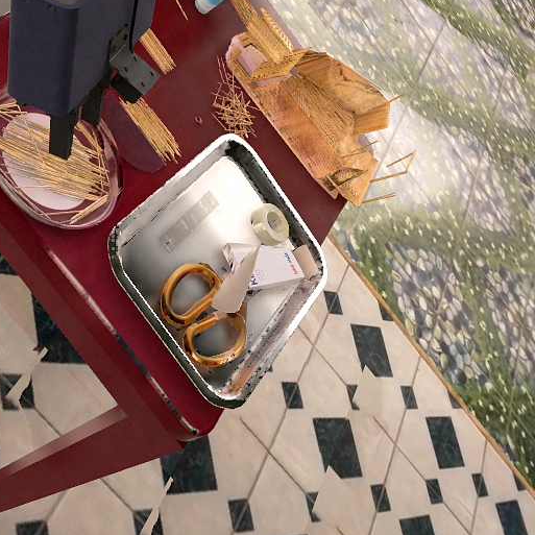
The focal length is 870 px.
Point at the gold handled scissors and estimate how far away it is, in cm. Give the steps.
Position in the image: (241, 319)
Opposite edges: (217, 310), (241, 352)
Apparent span = √((241 - 217)² + (352 - 310)²) = 48 px
Actual span ≈ 4.9 cm
Depth = focal length · actual span / apparent span = 870 · 4.9 / 48 = 88.8 cm
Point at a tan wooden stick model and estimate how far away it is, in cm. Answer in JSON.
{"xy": [307, 121], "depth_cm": 108.5}
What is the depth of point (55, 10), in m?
0.533
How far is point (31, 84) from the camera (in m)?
0.578
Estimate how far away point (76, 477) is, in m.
0.937
